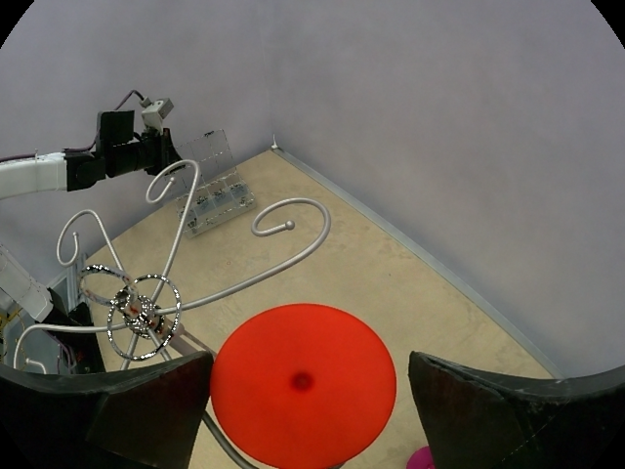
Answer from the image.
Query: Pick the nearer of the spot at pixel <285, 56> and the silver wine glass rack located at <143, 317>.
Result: silver wine glass rack located at <143, 317>
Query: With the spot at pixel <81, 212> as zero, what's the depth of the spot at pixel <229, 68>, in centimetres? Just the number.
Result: 42.0
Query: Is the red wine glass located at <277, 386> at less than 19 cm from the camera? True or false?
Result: true
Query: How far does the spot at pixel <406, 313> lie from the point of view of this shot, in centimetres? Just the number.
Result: 44.0
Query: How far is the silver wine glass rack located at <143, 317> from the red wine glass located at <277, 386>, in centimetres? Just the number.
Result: 8.3
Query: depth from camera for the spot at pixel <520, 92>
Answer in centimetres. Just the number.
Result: 21.6
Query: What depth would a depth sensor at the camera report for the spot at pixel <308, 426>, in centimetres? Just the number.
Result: 7.3
